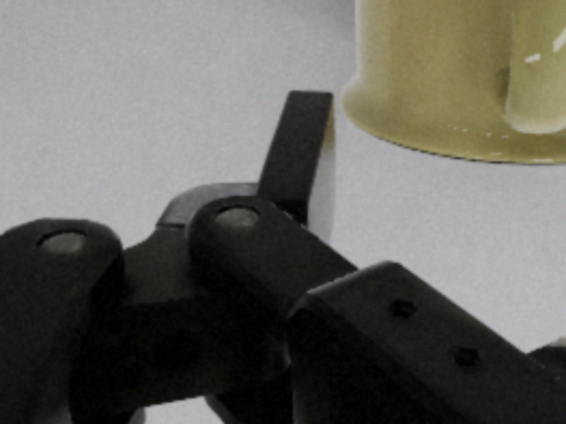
Input: what depth is the point at <132, 136> at
Tell me briefly.
Output: About 35.2 centimeters from the camera.
Input: What's the distance to the point at <298, 308> from the camera position? Tell me briefly.
Output: Around 9.6 centimeters.
Input: Find the depth of the point at <330, 319>. Tell me briefly.
Output: Roughly 9.2 centimeters from the viewpoint.
